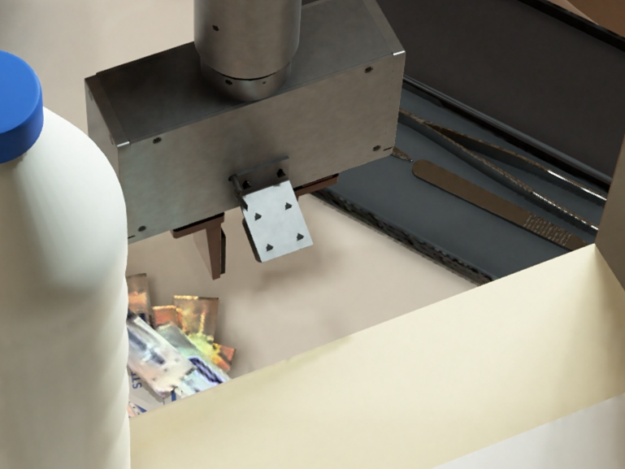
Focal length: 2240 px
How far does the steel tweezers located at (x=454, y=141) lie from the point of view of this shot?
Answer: The steel tweezers located at (x=454, y=141) sits about 125.3 cm away.
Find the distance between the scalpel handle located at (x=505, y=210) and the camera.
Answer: Around 122.8 cm.
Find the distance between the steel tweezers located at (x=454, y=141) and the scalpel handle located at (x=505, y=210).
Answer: Around 5.3 cm, point to point.
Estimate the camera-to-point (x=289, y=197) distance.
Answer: I'd say 108.3 cm.
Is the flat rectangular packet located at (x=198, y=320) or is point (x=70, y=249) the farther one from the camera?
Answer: The flat rectangular packet located at (x=198, y=320).
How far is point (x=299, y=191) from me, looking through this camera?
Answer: Roughly 110.9 cm.
